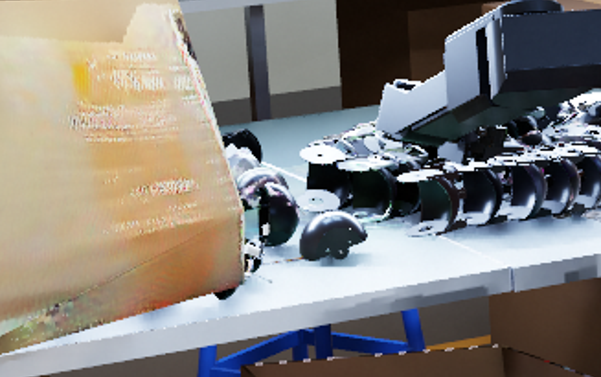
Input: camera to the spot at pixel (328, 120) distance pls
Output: approx. 4.1 m
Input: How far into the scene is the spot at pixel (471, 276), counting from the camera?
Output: approx. 2.9 m
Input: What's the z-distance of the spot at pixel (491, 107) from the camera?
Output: approx. 2.7 m
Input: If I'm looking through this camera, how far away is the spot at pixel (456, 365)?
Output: approx. 3.1 m
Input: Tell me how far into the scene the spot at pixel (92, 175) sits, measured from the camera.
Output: approx. 2.8 m
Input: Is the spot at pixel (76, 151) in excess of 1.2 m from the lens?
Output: yes
